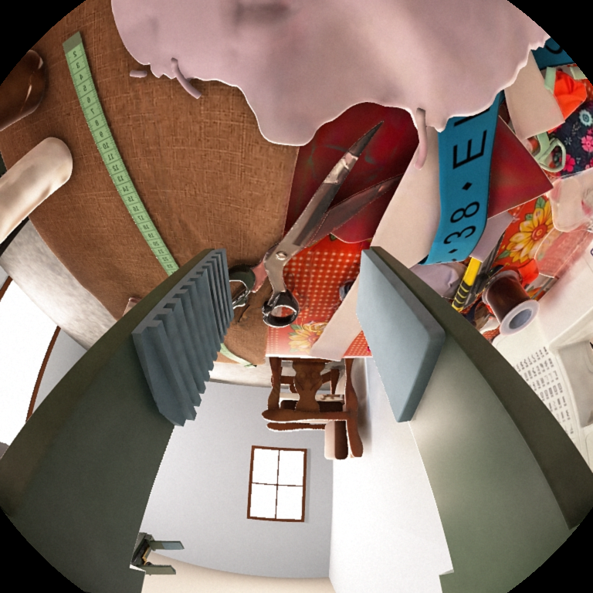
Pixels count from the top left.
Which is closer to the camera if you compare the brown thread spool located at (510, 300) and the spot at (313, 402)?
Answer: The brown thread spool located at (510, 300), I think.
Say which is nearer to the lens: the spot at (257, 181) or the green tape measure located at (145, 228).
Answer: The spot at (257, 181) is nearer the lens.
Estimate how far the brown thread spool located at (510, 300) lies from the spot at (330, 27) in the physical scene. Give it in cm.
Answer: About 29.0 cm apart.
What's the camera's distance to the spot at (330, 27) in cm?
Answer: Roughly 6.0 cm.
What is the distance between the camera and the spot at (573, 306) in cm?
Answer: It's roughly 17.4 cm from the lens.
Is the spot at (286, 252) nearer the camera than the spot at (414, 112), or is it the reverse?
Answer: The spot at (414, 112), it seems.
